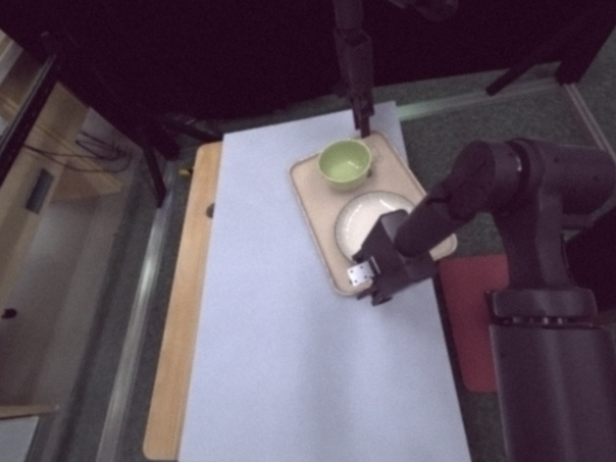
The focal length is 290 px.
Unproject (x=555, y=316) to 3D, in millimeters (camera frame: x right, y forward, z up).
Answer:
(165, 190, -57)

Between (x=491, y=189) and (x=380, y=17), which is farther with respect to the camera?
(x=380, y=17)

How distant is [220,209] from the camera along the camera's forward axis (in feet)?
2.542

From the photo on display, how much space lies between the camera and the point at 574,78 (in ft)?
4.425

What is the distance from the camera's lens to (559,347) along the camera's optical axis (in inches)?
7.13

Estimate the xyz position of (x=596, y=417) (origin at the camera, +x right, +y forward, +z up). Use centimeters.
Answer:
(17.2, 16.7, -11.2)

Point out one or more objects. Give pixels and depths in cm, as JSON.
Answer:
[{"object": "green ceramic bowl", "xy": [338, 165], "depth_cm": 73.7}]

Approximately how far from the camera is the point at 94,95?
142.9 cm

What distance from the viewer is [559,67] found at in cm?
137.7

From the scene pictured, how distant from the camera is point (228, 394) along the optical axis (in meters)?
0.564

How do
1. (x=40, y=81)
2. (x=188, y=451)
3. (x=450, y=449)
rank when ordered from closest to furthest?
(x=450, y=449)
(x=188, y=451)
(x=40, y=81)

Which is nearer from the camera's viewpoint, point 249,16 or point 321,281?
point 321,281

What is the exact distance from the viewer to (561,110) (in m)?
1.371

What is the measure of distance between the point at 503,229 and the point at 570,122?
1.575 m

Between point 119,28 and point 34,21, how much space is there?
0.335m

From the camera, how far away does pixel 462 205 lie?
0.247 metres

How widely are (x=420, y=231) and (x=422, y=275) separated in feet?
0.259

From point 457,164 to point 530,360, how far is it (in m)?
0.160
